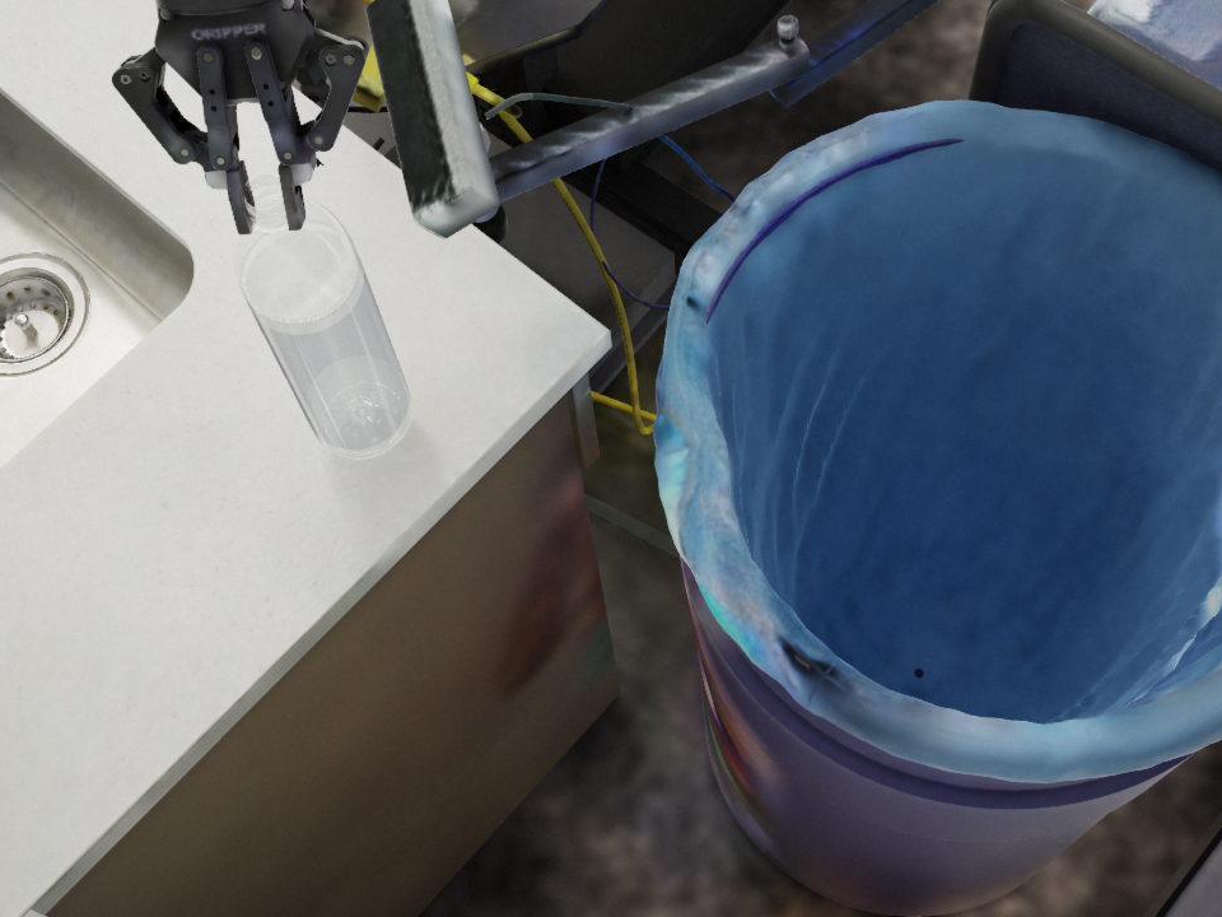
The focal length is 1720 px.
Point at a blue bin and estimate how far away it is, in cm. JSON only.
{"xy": [1090, 545], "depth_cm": 168.4}
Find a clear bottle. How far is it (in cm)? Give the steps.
Position in the image: (289, 297)
Opposite edges: (265, 338), (371, 290)
Size in pixels = √((371 - 265)² + (338 - 290)²) = 116 px
Actual size ≈ 6.9 cm
Depth = focal length · actual size / size in pixels = 1720 · 6.9 / 116 = 102.3 cm
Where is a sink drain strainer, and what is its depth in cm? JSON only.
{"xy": [13, 327], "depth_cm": 147.0}
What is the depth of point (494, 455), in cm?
122.0
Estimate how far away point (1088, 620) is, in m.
1.71
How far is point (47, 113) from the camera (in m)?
1.34
